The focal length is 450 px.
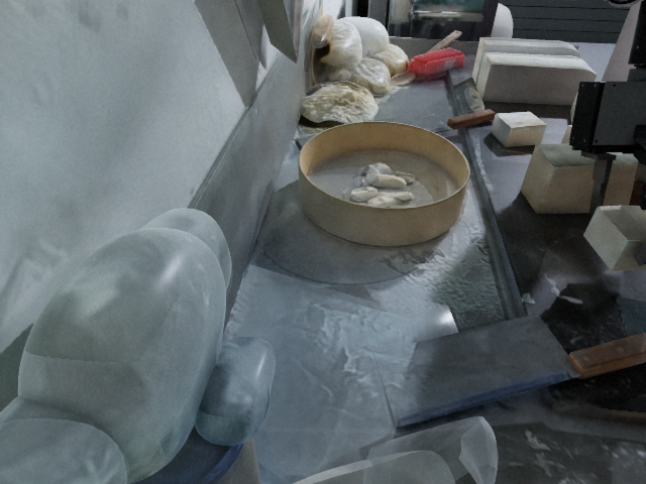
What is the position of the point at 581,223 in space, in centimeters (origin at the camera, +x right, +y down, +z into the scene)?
(42.4, -3.1, 73.6)

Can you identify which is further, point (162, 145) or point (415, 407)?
point (415, 407)

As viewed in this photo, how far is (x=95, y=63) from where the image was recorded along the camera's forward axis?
285 millimetres

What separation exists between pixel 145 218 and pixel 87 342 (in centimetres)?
18.6

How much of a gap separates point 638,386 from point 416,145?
0.561 metres

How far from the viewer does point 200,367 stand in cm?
25.5

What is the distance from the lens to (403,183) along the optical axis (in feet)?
2.700

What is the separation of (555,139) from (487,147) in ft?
0.534

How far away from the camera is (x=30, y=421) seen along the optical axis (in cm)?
18.8

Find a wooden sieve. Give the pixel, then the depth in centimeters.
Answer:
(323, 152), 89.2 centimeters

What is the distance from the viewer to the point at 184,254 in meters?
0.255

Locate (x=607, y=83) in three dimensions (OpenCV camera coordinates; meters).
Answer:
(0.349, -0.195, 0.552)

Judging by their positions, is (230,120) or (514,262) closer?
(230,120)

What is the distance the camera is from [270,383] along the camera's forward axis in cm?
28.3

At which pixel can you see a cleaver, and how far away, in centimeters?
(457,373), 52.3 centimeters

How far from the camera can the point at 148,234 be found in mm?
262

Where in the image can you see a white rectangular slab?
(550, 75)

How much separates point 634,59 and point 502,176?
0.309 metres

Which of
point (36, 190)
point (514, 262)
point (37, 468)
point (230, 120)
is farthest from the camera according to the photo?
point (514, 262)

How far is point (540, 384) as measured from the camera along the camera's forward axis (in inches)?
19.68
